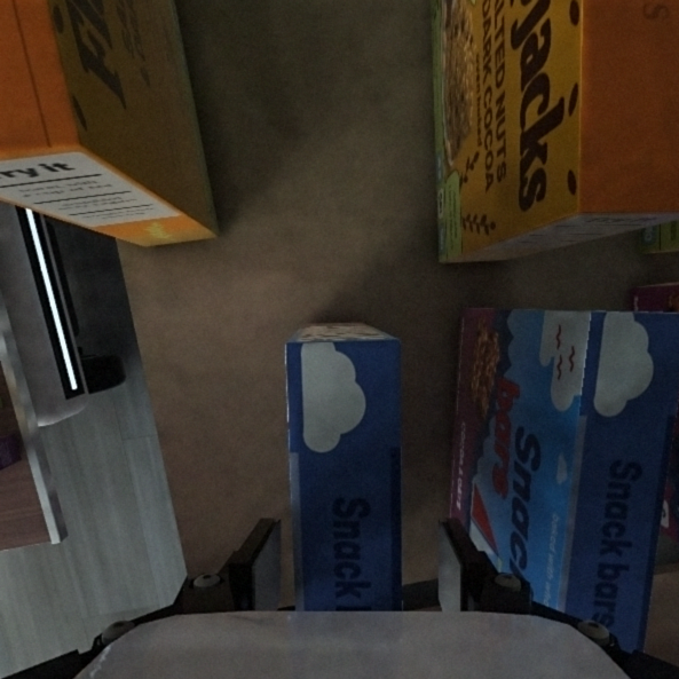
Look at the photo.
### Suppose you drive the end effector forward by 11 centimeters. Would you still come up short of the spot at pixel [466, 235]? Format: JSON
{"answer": false}

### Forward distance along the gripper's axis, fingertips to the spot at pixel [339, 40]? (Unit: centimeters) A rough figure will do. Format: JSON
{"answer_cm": 8}

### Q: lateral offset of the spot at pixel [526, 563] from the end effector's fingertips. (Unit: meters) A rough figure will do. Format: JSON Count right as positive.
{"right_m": 0.07}

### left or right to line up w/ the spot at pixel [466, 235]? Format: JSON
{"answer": "right"}

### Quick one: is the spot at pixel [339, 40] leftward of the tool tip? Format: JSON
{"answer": true}

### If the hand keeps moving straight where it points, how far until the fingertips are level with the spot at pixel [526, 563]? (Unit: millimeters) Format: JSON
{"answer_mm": 16}

